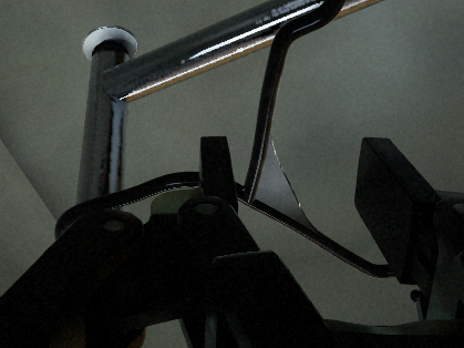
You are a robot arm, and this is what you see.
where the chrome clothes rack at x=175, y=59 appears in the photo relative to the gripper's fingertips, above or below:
above
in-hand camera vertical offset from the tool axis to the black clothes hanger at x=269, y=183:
down by 5.0 cm
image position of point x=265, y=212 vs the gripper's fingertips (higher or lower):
lower
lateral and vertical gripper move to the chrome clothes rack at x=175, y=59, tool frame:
left by 3.1 cm, then down by 2.0 cm
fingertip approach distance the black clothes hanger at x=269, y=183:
8.6 cm
